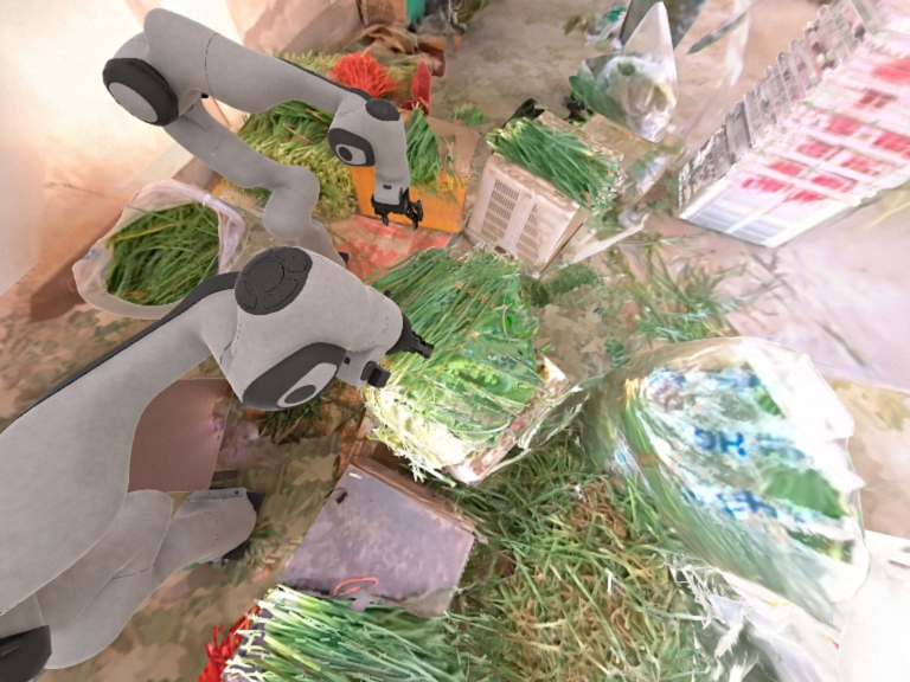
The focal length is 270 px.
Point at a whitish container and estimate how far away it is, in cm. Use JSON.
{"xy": [100, 266], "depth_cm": 74.9}
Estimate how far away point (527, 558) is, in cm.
74.7
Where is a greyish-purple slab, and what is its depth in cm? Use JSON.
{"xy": [341, 540], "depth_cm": 63.8}
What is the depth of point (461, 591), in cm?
63.1
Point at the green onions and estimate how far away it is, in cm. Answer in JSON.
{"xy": [575, 160], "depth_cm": 100.8}
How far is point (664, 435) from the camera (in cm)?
70.2
